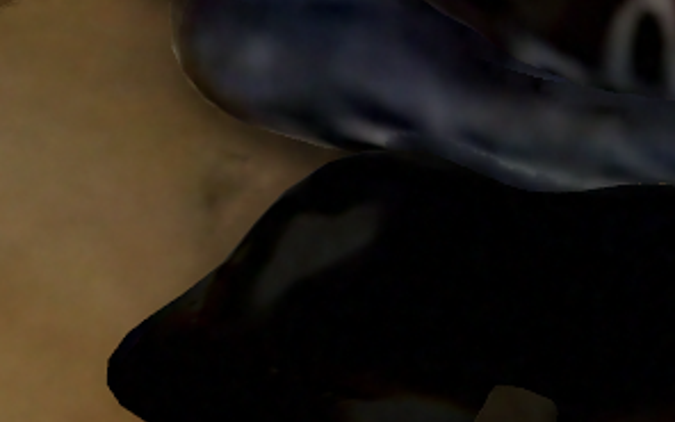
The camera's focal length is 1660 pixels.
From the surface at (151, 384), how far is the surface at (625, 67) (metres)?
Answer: About 0.141 meters.
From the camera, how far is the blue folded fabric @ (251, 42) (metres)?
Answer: About 0.492 meters.
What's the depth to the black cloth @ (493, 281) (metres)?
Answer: About 0.425 meters.
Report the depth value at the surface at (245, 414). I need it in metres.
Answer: About 0.406 meters.
